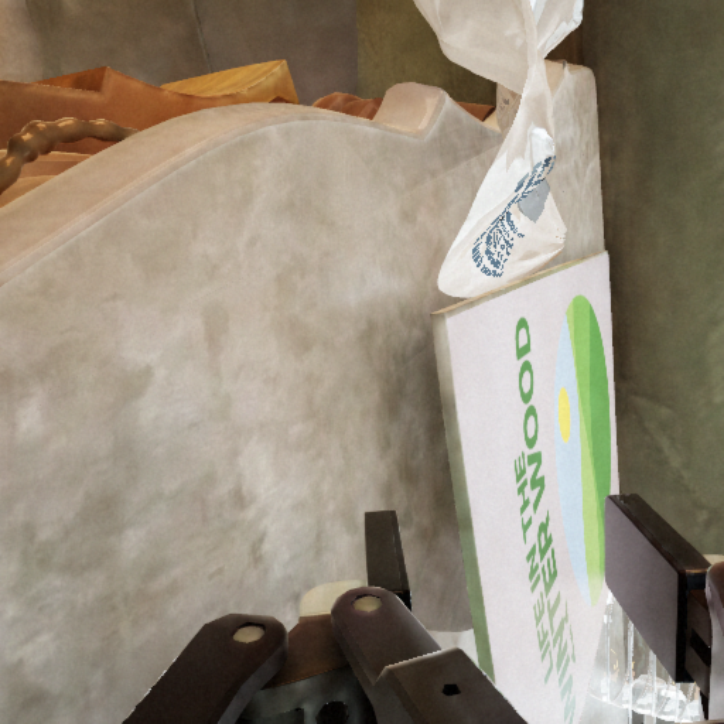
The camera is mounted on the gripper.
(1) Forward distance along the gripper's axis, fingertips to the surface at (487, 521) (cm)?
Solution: 2.5 centimetres.
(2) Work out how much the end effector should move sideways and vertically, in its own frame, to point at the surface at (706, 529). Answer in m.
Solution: Right by 0.166 metres; down by 0.101 metres.
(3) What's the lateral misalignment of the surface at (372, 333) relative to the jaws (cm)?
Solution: Left by 2.6 centimetres.
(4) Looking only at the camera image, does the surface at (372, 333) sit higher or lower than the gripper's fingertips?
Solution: Higher.
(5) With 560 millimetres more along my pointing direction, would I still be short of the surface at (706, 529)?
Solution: No.
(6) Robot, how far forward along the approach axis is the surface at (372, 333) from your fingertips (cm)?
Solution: 3.2 centimetres.
